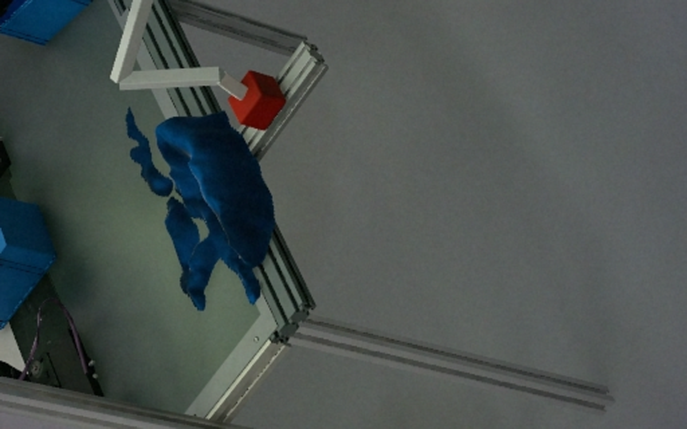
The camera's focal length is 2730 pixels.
(1) Can you tell if the crumpled blue cloth at [218, 176] is more than 2.1 m away from the camera?
Solution: yes
(2) Depth of the spot at pixel [42, 170] from the viewer?
Solution: 4.94 m
(3) How much distance separates the camera from the spot at pixel [171, 119]?
Solution: 4.53 m
(4) depth from camera for the spot at pixel [220, 279]
Solution: 4.47 m
(5) Depth estimate for the spot at pixel [246, 219], please.
Solution: 4.38 m
